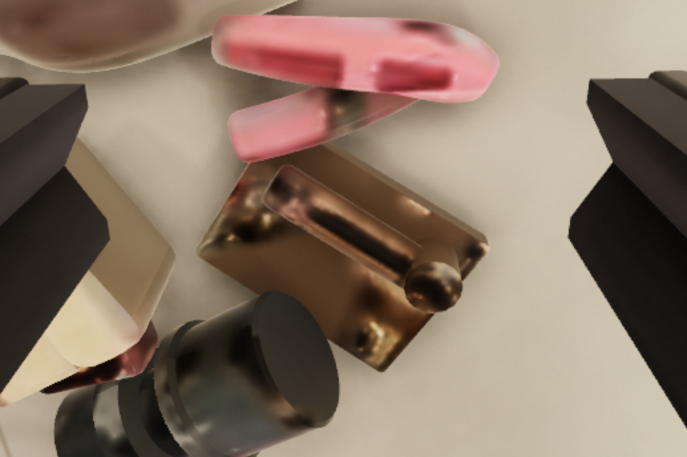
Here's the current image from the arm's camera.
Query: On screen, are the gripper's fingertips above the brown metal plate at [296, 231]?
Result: Yes
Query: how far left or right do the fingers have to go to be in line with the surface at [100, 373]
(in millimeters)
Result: 46mm to the left
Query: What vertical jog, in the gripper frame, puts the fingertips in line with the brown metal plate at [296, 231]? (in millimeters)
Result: 34mm down
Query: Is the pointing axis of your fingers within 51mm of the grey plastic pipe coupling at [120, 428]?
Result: No
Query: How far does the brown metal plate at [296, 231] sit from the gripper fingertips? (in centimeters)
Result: 5.9cm
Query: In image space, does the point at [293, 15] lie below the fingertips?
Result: No
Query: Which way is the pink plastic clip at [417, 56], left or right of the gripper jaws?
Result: Right
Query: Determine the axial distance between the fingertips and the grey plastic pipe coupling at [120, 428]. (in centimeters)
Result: 2.4cm
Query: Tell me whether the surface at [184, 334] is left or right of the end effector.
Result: Left
